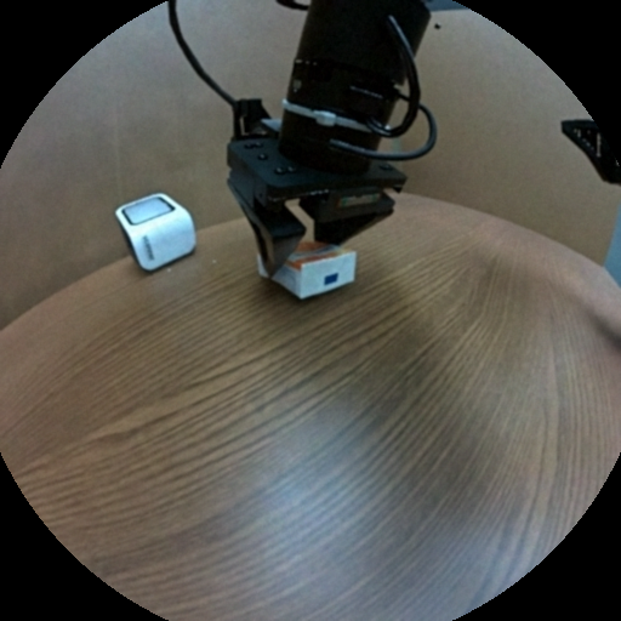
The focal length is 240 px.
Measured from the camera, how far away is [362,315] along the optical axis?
6.38 inches

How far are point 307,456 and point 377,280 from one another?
0.16 meters

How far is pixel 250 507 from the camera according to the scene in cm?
6.6

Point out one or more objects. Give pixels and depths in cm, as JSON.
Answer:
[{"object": "white barcode scanner", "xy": [159, 224], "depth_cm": 23.9}]

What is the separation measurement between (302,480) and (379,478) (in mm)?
30

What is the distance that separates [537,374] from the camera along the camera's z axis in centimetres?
10.0

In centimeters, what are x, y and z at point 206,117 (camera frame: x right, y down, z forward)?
(-19.3, -36.0, 30.2)

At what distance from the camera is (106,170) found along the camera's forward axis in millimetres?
238

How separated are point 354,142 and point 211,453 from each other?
0.16m

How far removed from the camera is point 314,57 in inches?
2.29

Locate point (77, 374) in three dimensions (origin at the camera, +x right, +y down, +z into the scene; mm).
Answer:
(-182, 50, 114)

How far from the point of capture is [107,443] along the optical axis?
7.8 cm

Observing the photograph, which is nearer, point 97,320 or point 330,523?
point 330,523

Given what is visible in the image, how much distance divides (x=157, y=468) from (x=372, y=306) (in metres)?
0.17

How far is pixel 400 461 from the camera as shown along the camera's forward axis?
7.9cm

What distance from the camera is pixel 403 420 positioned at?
0.10 metres

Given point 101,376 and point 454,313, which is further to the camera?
point 454,313
